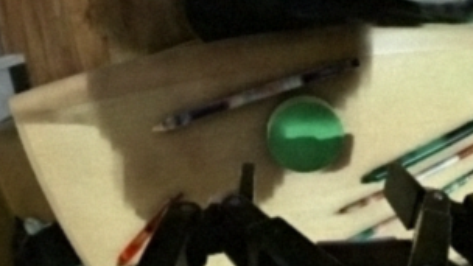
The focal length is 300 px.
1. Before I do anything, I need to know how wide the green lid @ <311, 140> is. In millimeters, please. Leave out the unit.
58
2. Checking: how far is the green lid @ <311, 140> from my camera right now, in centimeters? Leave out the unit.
23.0
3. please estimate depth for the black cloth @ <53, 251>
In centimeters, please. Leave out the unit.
59.9
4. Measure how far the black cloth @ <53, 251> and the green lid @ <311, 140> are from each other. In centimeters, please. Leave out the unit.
77.3
